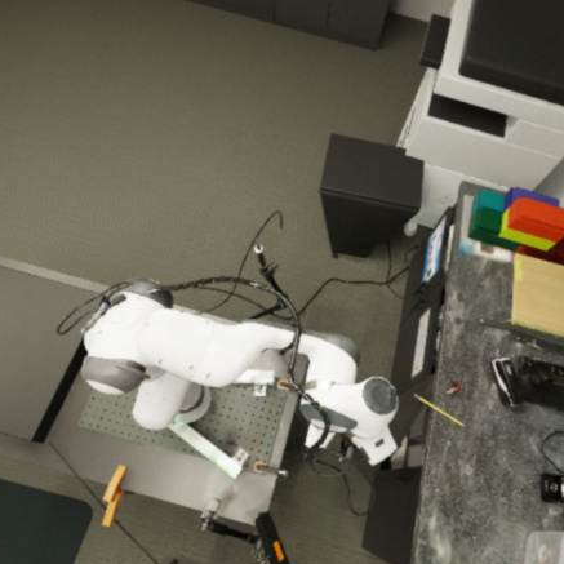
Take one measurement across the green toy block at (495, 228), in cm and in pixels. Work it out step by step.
True size ≈ 12.1 cm
Opposite edges: (491, 245), (500, 214)
Size in pixels = √((500 - 491)² + (245 - 214)²) = 32 px
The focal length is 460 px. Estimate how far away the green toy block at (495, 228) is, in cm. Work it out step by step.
Depth = focal length × true size / size in pixels = 460 × 12.1 / 32 = 173.9 cm
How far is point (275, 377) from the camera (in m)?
1.564
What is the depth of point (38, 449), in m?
1.398
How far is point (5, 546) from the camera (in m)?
1.897
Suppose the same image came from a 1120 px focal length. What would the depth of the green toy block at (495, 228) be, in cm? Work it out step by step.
Depth = focal length × true size / size in pixels = 1120 × 12.1 / 32 = 423.5 cm
